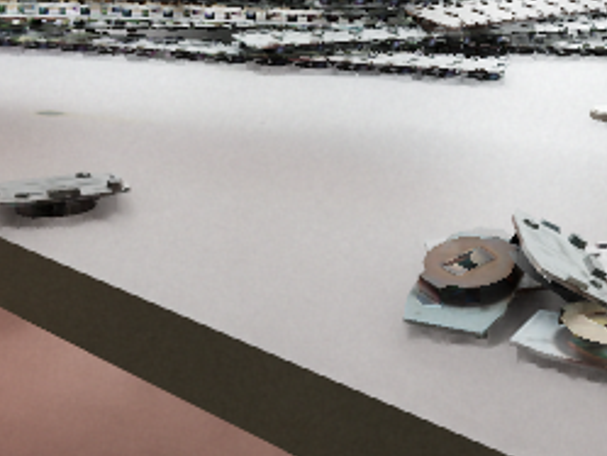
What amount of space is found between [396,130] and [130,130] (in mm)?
83

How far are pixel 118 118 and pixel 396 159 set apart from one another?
0.099m

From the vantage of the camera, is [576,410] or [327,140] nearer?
[576,410]

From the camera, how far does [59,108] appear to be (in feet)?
1.116

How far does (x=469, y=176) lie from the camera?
0.867 feet

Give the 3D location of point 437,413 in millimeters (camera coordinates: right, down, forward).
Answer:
(20, 28, 143)

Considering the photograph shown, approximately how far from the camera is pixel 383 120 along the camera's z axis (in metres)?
0.327

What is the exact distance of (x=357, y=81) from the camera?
0.392 m

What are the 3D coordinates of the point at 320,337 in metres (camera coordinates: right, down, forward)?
(0.003, 0.019, 0.169)

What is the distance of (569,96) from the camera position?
369 millimetres

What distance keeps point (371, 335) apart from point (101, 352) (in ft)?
0.204

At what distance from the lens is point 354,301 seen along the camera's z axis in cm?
18.4

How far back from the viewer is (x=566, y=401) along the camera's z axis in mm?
146

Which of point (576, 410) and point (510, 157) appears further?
point (510, 157)

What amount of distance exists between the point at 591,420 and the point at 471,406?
18mm

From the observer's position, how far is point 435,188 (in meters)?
0.253
